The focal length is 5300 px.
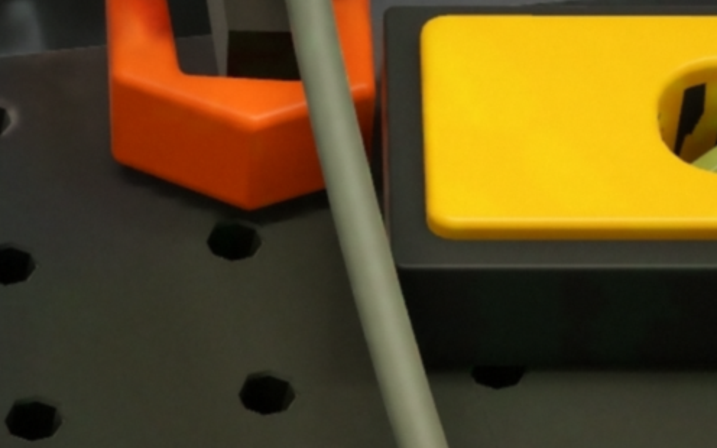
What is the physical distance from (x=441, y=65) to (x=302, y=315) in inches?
1.26

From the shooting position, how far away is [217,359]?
1.890ft

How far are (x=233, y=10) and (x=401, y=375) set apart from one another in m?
0.07

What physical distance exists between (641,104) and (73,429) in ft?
0.24

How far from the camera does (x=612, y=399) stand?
1.876 feet

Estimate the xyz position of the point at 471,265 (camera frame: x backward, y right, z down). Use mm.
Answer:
(-565, 12, 4)

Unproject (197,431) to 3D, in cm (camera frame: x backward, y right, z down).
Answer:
(-56.7, -1.7, 2.2)

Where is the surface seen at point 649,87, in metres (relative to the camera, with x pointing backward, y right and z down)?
(-0.584, 0.032, -0.015)

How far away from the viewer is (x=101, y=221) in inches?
23.34

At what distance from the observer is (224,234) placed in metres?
0.59

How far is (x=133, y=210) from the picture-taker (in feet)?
1.95

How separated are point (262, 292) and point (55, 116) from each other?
0.04m

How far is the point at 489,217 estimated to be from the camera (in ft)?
1.86

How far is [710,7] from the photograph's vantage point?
1.965 ft

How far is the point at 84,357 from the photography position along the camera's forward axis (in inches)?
22.67

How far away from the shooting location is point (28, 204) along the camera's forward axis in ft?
1.95
